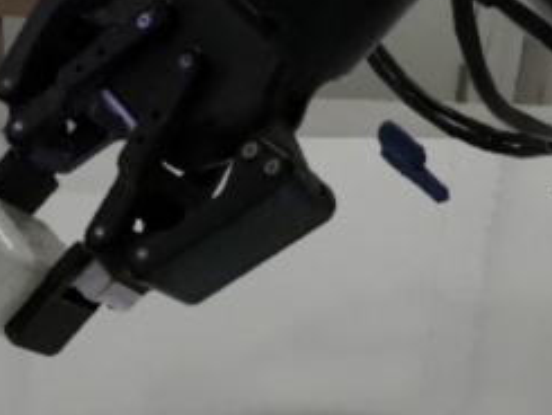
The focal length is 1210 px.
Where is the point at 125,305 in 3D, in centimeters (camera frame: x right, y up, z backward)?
(-4.6, -3.0, -37.3)

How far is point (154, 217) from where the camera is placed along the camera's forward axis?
0.386 metres

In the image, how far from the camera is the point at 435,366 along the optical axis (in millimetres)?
512

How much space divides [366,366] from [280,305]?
0.214ft

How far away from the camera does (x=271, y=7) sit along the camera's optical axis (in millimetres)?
349

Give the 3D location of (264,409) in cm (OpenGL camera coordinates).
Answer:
(-0.4, -7.9, -46.8)

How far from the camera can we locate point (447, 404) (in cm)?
48.1

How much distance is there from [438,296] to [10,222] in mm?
256

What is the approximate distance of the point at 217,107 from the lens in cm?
36.2

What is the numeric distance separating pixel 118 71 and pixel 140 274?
0.072 metres

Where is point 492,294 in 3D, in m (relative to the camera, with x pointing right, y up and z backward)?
(0.106, -0.043, -0.588)

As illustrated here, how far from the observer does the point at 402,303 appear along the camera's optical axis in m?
0.570

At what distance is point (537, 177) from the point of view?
0.762 meters

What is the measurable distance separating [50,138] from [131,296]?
67 mm

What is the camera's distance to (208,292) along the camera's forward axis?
0.365 m

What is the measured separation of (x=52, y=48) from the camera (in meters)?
0.425
